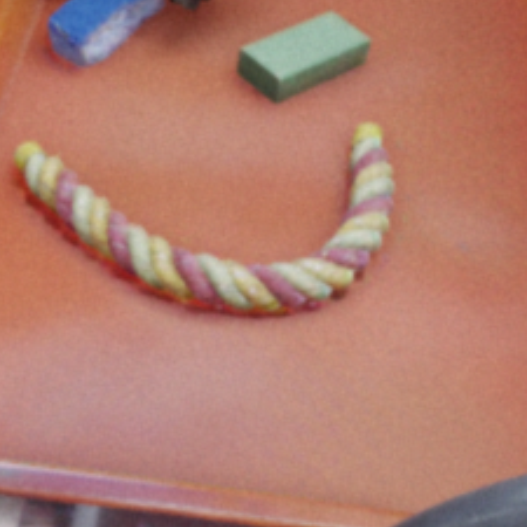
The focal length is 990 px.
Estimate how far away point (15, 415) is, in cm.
33.6
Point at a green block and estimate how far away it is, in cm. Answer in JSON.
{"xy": [310, 52], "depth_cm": 46.3}
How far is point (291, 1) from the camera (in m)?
0.515
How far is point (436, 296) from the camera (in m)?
0.393
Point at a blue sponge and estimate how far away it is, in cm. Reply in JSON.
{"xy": [101, 1], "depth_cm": 47.1}
